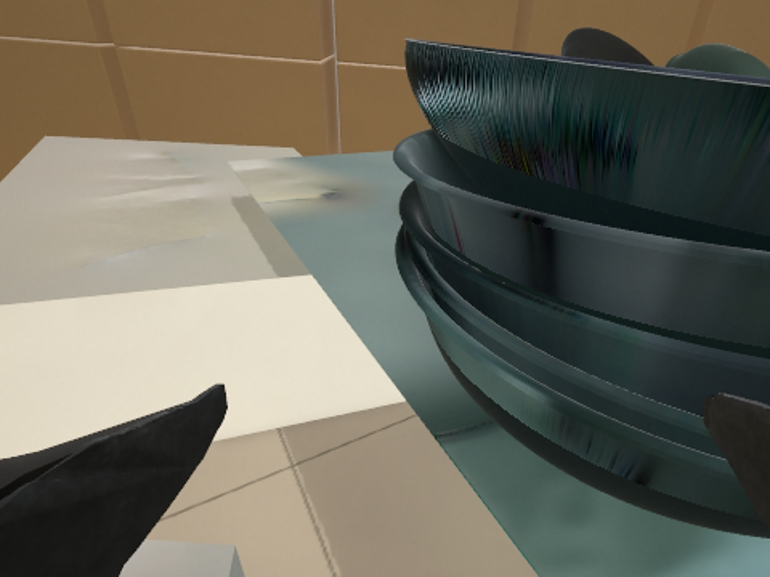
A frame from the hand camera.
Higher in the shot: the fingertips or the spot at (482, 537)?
the fingertips

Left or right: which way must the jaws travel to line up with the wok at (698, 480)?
right

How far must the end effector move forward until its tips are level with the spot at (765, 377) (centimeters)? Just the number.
3

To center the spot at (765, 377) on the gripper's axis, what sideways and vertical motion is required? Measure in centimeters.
right: 9; down: 1

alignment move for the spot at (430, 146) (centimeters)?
left: 1; up: 8

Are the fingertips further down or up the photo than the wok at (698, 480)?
up

